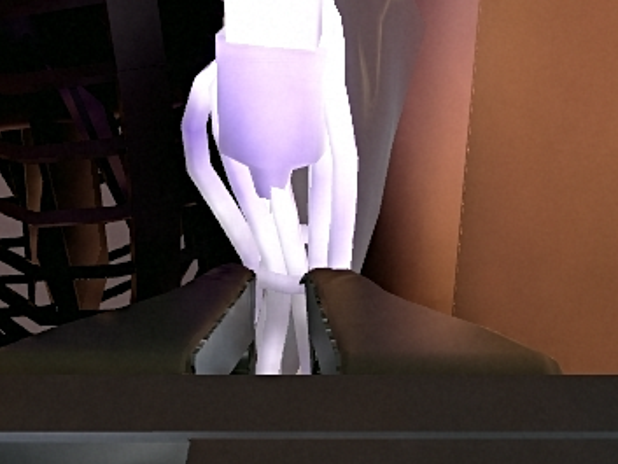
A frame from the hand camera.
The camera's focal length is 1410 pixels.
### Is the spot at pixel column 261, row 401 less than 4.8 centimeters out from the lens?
no

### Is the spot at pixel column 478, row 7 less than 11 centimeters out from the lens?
no

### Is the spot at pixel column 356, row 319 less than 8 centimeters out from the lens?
no

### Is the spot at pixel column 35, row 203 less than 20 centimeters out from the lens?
no

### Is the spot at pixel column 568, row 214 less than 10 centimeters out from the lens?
no

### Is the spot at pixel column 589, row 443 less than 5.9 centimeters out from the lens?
no

